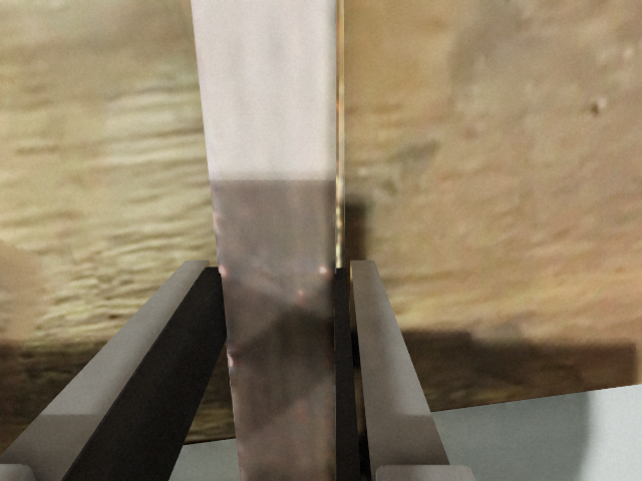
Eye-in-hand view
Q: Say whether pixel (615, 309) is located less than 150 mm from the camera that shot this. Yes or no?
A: yes
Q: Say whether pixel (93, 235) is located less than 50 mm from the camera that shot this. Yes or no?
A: no
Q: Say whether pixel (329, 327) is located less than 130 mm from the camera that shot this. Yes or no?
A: yes
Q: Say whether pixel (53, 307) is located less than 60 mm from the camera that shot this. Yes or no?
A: no
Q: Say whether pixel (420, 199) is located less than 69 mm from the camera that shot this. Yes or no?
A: no
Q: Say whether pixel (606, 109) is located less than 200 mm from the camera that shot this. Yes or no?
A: yes
